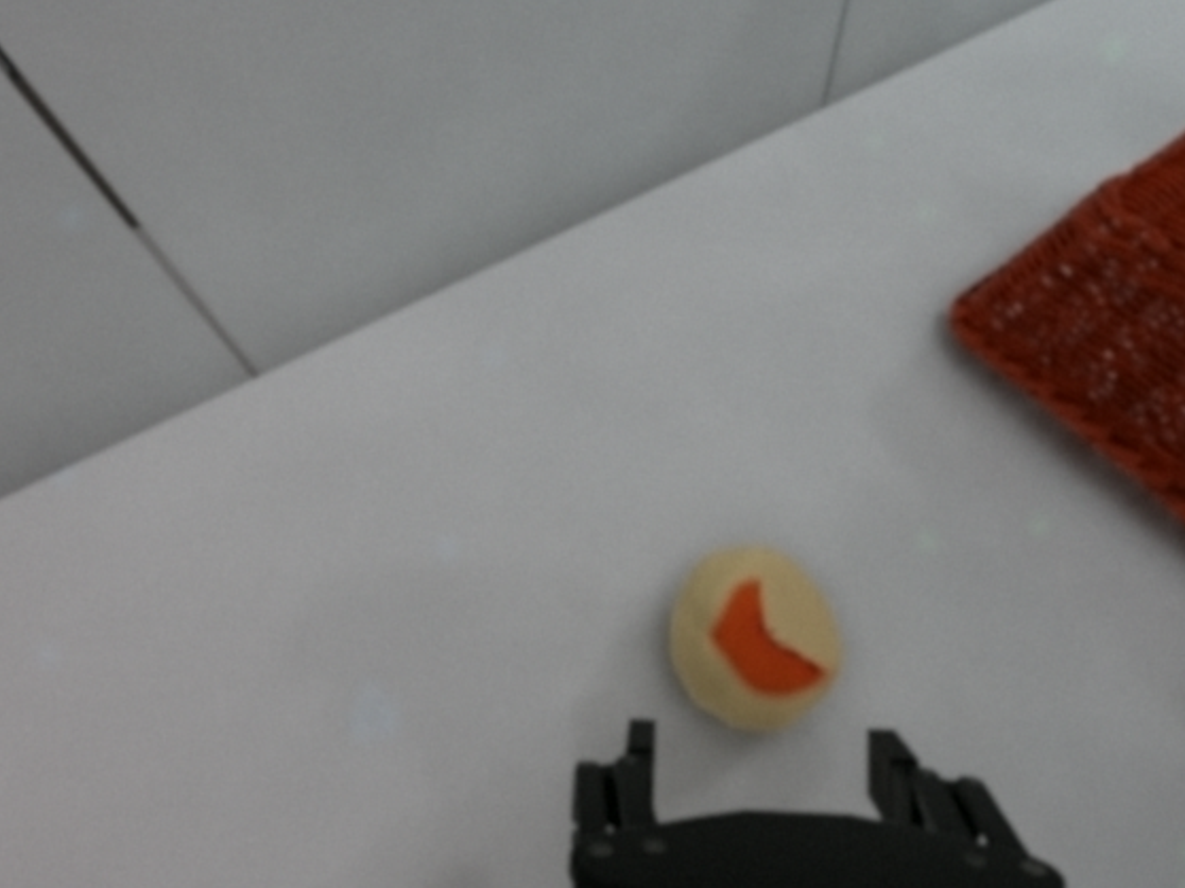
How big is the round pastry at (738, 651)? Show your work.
Physical span ≈ 5.8 cm
Edge pixels: (692, 698), (810, 580)
Span in pixels = √((810 - 692)² + (698 - 580)²) = 167 px
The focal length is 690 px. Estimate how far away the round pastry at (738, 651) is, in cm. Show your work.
Depth = focal length · physical span / span in pixels = 690 · 5.8 / 167 = 24.0 cm
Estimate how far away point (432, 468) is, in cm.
31.0
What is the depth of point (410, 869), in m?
0.22
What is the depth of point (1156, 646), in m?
0.27
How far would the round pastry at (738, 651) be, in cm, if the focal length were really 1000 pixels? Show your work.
Depth = focal length · physical span / span in pixels = 1000 · 5.8 / 167 = 34.7 cm
